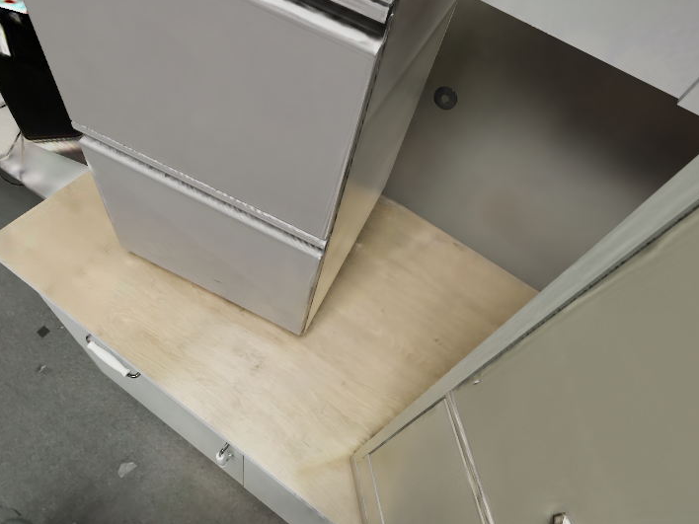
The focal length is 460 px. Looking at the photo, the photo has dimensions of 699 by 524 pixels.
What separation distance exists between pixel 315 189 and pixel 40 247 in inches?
26.04

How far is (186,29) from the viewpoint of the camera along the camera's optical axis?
1.375 feet

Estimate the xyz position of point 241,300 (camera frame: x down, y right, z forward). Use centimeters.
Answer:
(6.9, -19.3, 81.8)

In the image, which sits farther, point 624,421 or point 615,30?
point 615,30

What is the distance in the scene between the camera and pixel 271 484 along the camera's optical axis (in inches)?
39.43

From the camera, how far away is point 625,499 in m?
0.24

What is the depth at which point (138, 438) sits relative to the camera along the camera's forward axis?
1.52m

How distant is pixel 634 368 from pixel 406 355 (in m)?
0.69

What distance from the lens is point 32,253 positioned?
2.833 feet

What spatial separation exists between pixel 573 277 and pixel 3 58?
1.27 metres

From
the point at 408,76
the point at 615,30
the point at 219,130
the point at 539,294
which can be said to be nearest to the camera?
the point at 539,294

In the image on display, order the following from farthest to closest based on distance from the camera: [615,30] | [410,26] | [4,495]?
1. [4,495]
2. [615,30]
3. [410,26]

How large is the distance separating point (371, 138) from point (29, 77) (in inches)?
37.34

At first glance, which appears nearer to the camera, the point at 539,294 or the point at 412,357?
the point at 539,294

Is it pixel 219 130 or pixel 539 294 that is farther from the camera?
pixel 219 130

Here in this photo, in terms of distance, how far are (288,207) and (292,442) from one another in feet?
1.42

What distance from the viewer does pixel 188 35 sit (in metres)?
0.42

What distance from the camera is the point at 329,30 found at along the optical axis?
0.37 m

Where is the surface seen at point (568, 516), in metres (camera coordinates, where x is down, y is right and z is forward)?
(0.153, 0.131, 0.278)

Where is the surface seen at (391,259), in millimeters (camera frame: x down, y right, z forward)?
(-6, 92, 1019)

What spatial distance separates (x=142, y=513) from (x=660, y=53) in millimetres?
1706

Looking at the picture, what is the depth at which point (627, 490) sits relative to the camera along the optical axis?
9.26 inches

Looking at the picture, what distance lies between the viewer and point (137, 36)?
0.45 meters
